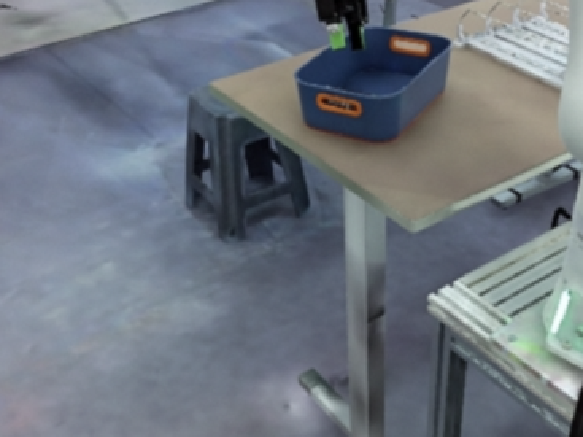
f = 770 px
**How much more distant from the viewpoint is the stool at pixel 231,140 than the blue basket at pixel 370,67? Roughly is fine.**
~0.9 m

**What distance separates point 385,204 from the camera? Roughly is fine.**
~1.1 m

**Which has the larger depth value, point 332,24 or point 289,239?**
point 289,239

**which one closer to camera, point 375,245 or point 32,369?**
point 375,245

